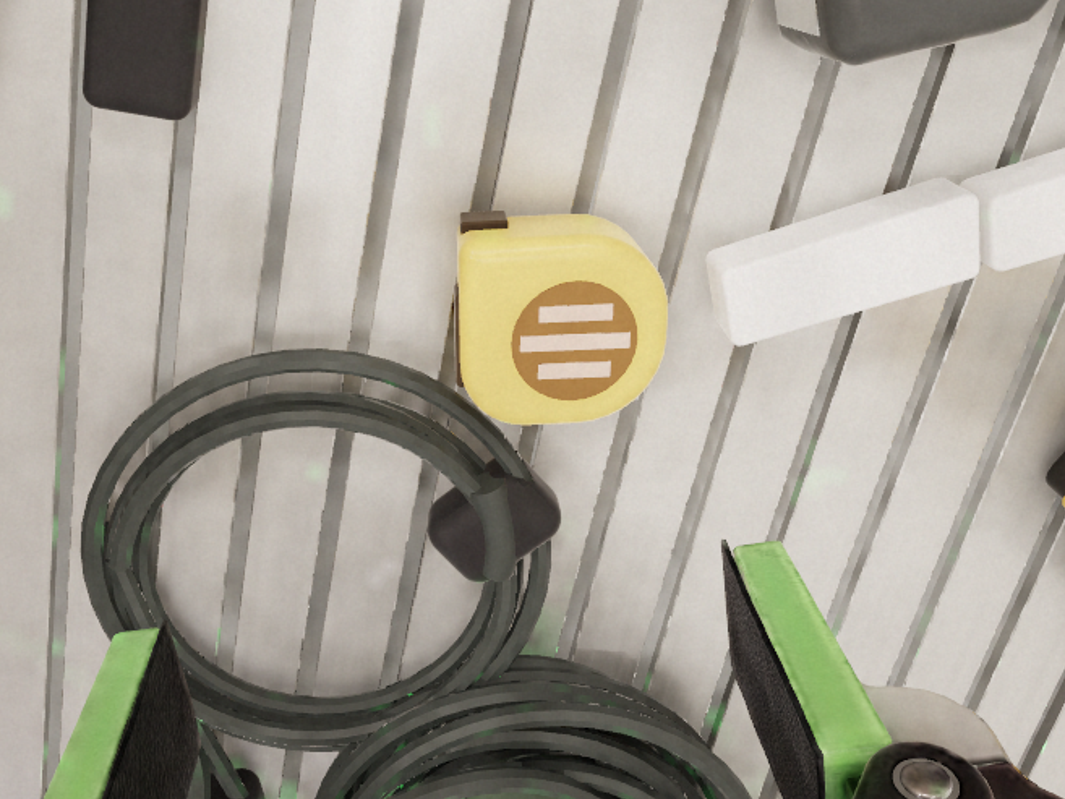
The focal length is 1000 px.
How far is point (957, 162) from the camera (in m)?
0.29
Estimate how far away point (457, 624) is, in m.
0.35
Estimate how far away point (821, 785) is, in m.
0.10
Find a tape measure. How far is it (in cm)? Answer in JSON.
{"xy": [574, 331], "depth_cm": 27.3}
